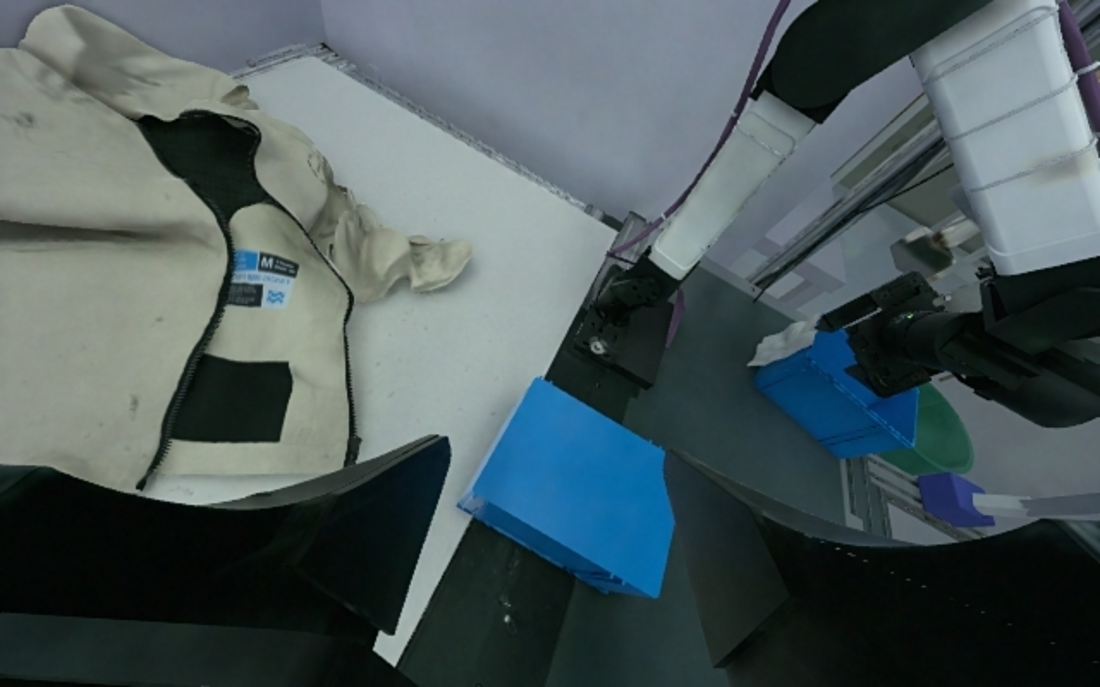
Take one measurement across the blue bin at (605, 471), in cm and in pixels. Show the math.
Actual span ≈ 19.4 cm
Edges: (495, 439), (670, 540)
Apparent span = √((670 - 495)² + (540 - 439)²) = 202 px
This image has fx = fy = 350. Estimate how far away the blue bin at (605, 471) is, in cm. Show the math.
Distance = focal length · actual span / apparent span = 350 · 19.4 / 202 = 33.6 cm
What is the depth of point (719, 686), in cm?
38.8
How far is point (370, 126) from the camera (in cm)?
65.2
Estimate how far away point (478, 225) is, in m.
0.614
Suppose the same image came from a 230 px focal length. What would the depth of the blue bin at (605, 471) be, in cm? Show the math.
Distance = focal length · actual span / apparent span = 230 · 19.4 / 202 = 22.1 cm
